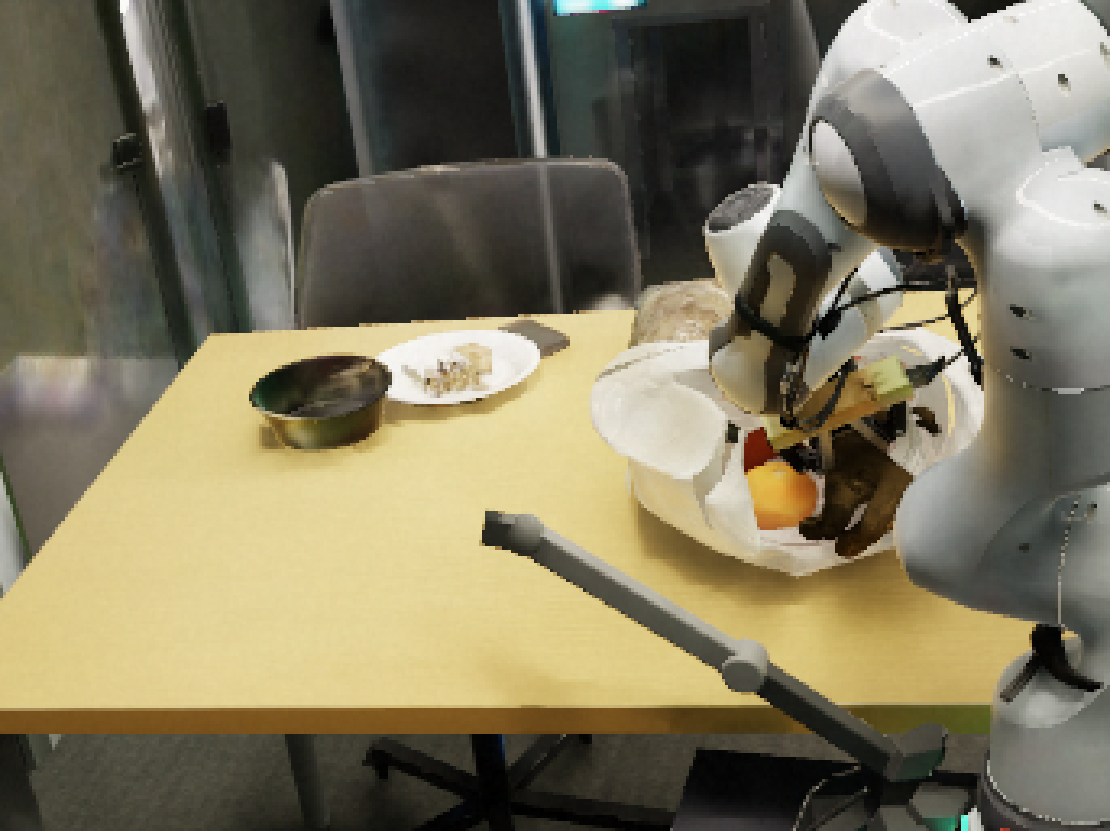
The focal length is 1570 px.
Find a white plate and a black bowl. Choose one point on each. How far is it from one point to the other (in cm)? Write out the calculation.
White plate: at (522, 350), depth ~ 207.1 cm
Black bowl: at (309, 399), depth ~ 202.9 cm
Difference in the image plane ~ 28.4 cm
Depth difference = 207.1 - 202.9 = 4.2 cm
Straight-line distance = sqrt(difference in the image plane**2 + depth difference**2) = sqrt(28.4**2 + 4.2**2) = 28.7 cm
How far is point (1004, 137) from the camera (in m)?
0.913
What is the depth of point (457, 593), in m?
1.585
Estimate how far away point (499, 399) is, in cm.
198.5
